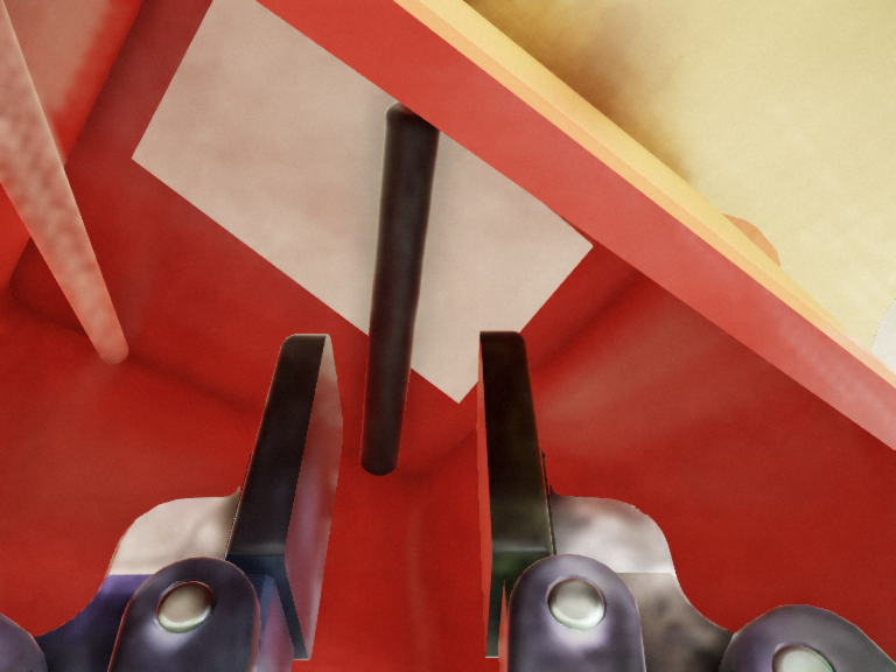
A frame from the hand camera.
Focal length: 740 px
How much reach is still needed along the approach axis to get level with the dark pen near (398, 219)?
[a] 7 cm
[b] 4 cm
[b]

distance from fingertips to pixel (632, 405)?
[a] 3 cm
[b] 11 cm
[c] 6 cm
[c]

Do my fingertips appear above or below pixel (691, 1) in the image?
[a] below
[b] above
[a]

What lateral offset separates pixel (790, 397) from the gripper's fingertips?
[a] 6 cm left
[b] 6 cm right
[b]

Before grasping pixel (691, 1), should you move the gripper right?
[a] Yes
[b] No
[a]

